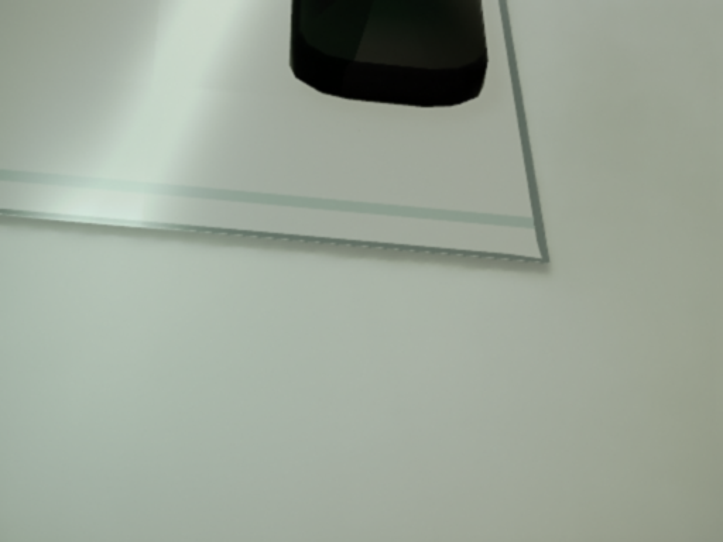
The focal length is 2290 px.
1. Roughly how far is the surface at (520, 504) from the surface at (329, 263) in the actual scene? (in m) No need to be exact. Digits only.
0.08
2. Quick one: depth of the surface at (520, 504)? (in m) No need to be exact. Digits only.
0.41
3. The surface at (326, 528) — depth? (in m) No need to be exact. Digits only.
0.40
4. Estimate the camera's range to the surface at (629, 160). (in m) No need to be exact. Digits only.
0.52
